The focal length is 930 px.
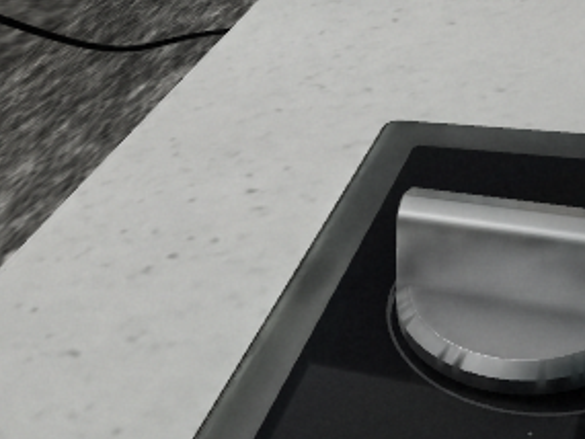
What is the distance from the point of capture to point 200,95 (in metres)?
0.26

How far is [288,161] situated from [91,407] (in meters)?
0.08

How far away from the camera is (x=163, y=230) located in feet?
0.68

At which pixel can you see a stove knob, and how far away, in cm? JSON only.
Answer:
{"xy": [577, 282], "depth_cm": 14.6}

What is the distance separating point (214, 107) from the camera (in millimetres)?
249

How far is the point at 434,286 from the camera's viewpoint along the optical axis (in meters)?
0.16

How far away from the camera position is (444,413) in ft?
0.48

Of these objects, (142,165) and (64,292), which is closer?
(64,292)

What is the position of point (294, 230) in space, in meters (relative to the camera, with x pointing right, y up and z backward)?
(0.000, -0.002, -0.199)

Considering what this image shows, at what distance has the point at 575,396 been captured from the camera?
14.5cm

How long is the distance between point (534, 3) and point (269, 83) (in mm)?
81

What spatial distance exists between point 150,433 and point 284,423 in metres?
0.03

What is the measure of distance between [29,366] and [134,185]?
6.0cm

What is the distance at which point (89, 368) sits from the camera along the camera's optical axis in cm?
17.3

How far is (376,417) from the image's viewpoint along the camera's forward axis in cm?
14.7

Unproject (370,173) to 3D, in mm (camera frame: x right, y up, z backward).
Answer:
(17, 10, -204)

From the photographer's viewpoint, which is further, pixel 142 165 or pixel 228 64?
pixel 228 64

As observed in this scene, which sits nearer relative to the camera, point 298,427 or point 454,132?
point 298,427
